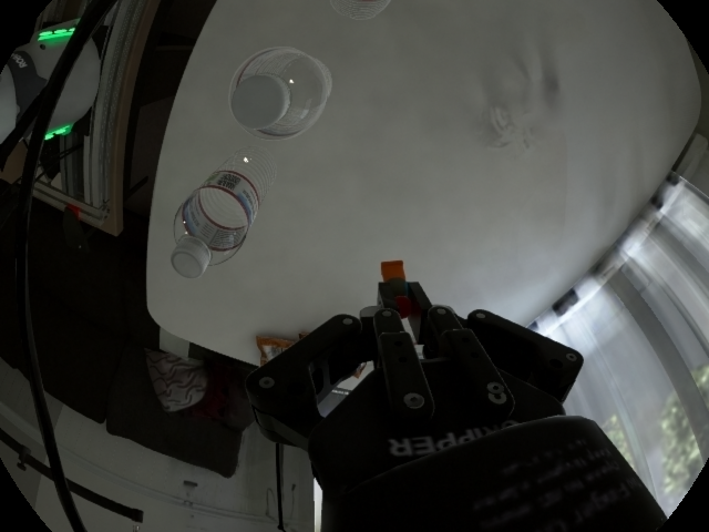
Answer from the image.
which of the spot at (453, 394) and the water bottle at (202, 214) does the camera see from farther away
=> The water bottle at (202, 214)
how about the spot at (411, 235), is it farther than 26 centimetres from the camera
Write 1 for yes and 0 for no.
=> 1
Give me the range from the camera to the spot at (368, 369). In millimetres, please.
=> 643 millimetres
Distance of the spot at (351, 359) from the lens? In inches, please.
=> 4.6 inches
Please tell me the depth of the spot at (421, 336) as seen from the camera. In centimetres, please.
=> 13.7 centimetres
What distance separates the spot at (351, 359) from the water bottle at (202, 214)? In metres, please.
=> 0.147 metres
